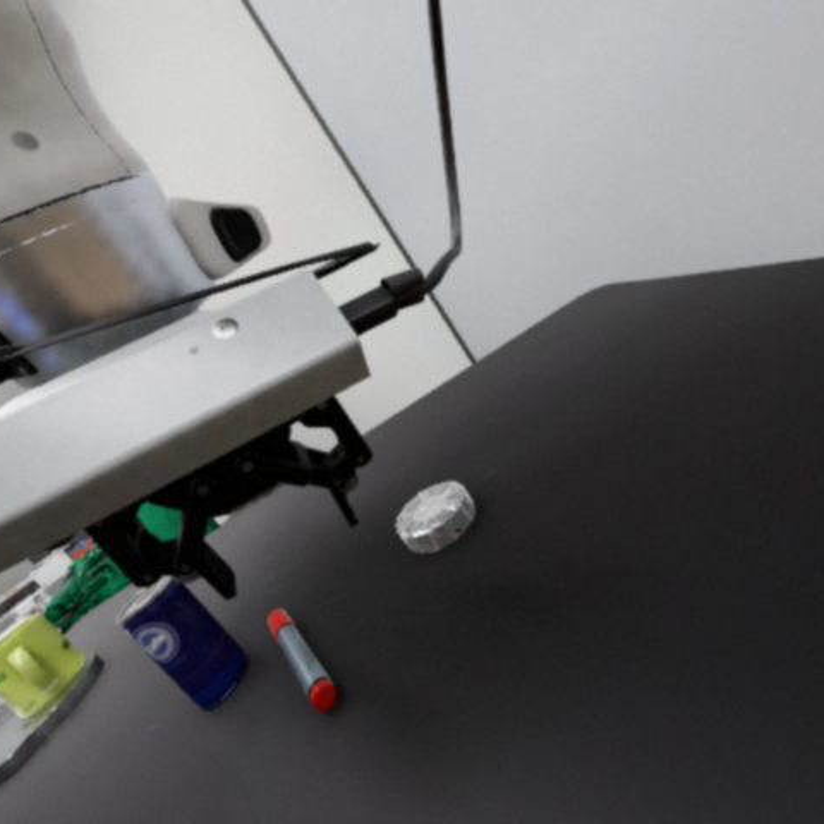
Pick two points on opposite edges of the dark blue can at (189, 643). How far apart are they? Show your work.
True size: about 11.7 cm
Edge pixels: (138, 592), (235, 689)
Apparent size = sqrt((235 - 138)^2 + (689 - 592)^2) = 137 px
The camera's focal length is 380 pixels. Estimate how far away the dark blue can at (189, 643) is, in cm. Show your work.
Distance from the camera = focal length * true size / apparent size = 380 * 11.7 / 137 = 32.5 cm
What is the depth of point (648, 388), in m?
0.33
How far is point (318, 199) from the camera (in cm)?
120.9
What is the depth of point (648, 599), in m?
0.18
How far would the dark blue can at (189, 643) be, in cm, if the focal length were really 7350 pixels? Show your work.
Distance from the camera = focal length * true size / apparent size = 7350 * 11.7 / 137 = 627.7 cm
